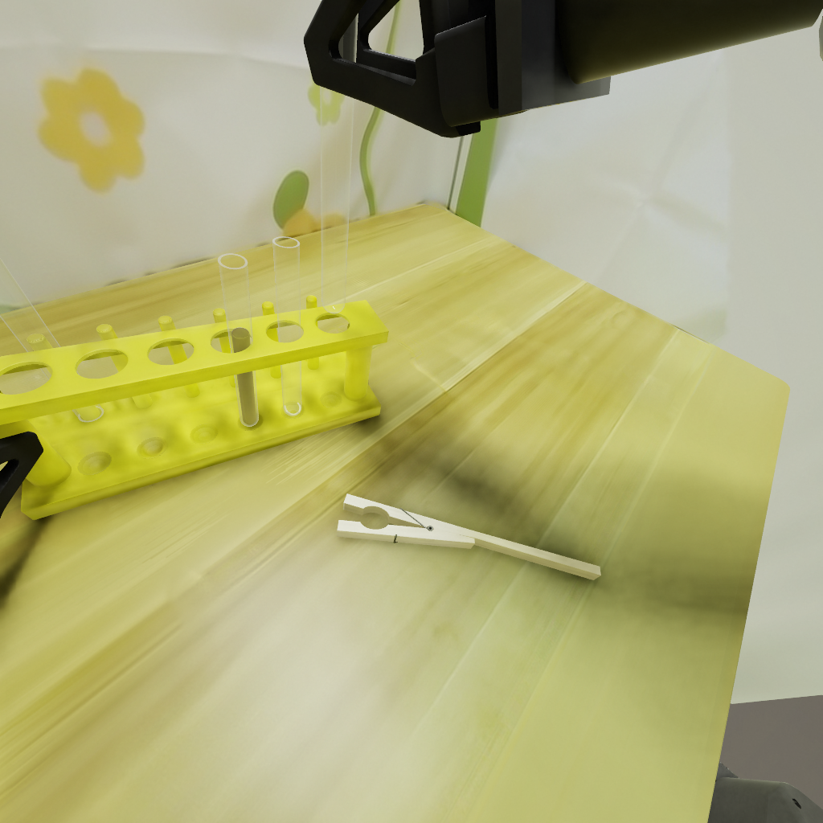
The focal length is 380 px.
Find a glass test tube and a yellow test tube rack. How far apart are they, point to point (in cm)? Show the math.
Glass test tube: at (239, 293), depth ≈ 19.3 cm
Yellow test tube rack: at (128, 441), depth ≈ 25.6 cm
Offset across the image ≈ 13.2 cm
Depth offset = 25.6 - 19.3 = 6.3 cm
Distance = sqrt(offset across the image^2 + depth offset^2) = sqrt(13.2^2 + 6.3^2) = 14.6 cm
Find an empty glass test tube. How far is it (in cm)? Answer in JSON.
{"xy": [283, 250], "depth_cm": 20.3}
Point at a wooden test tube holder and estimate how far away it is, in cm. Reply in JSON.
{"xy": [460, 538], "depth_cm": 25.3}
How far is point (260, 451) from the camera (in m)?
0.283
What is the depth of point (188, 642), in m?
0.200
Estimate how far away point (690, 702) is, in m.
0.221
